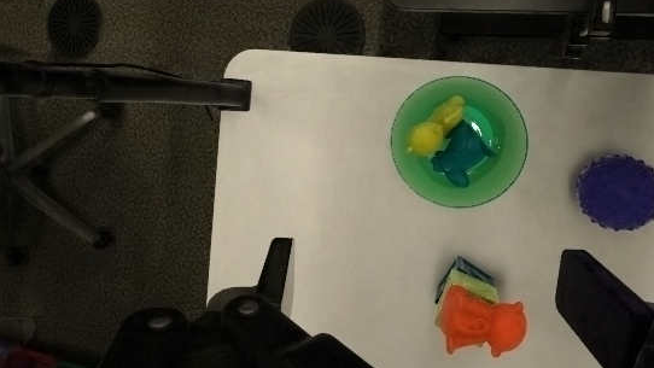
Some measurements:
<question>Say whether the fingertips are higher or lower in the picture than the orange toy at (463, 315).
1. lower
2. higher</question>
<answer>2</answer>
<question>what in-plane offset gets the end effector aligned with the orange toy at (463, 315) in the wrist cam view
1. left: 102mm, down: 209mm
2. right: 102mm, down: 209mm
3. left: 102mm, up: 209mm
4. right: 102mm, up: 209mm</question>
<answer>2</answer>
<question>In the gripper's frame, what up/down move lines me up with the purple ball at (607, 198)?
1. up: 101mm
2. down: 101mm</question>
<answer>2</answer>
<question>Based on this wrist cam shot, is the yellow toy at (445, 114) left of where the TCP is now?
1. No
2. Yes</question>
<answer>1</answer>
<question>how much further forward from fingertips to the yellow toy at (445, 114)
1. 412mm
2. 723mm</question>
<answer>1</answer>
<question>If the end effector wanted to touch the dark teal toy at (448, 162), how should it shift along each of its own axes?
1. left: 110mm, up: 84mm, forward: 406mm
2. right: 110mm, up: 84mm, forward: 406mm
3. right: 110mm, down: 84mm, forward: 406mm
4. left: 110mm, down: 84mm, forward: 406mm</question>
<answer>3</answer>
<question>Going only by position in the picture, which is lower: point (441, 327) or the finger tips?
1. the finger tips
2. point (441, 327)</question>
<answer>2</answer>
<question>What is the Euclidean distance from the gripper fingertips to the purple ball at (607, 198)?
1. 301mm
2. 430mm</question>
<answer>2</answer>
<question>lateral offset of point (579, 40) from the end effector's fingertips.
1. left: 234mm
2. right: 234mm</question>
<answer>2</answer>
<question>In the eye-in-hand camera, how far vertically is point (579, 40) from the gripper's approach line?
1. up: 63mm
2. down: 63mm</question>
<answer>1</answer>
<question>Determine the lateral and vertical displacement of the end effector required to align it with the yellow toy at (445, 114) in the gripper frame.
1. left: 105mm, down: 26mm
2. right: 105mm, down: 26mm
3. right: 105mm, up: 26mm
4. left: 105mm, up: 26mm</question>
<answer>2</answer>
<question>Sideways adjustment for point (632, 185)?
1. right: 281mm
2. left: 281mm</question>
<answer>1</answer>
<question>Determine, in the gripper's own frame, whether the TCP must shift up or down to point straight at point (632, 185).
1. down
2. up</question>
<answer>1</answer>
